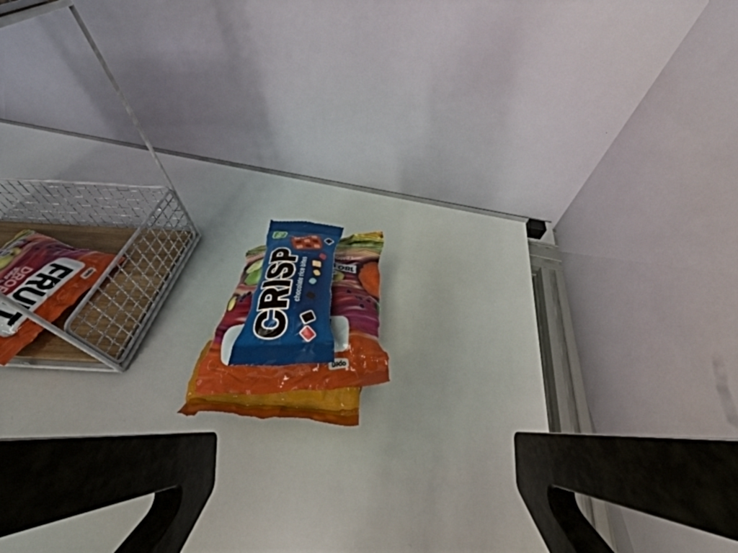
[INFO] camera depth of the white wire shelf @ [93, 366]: 285 mm
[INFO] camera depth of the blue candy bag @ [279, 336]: 183 mm
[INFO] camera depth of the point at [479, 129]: 389 mm
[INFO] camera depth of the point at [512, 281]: 374 mm
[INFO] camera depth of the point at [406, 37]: 336 mm
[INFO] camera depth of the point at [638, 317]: 276 mm
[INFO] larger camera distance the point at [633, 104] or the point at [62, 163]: the point at [62, 163]
